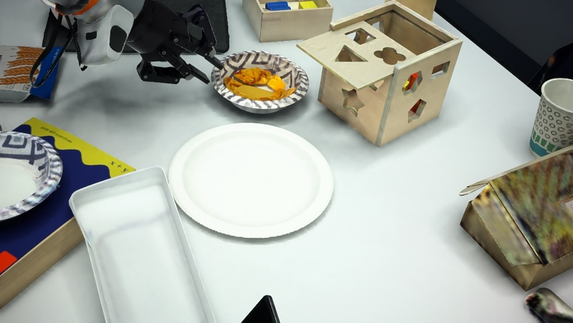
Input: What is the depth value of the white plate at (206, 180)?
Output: 88.3 cm
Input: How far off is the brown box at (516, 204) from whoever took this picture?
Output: 80.0 cm
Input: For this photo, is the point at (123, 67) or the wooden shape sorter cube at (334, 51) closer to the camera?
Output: the wooden shape sorter cube at (334, 51)
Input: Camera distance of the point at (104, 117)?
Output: 96.0 cm
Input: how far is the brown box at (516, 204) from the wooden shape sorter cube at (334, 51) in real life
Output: 31.9 cm
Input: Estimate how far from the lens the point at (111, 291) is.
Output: 70.7 cm
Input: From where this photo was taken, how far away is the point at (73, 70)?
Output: 103.8 cm
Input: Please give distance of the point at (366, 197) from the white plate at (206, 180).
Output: 22.0 cm
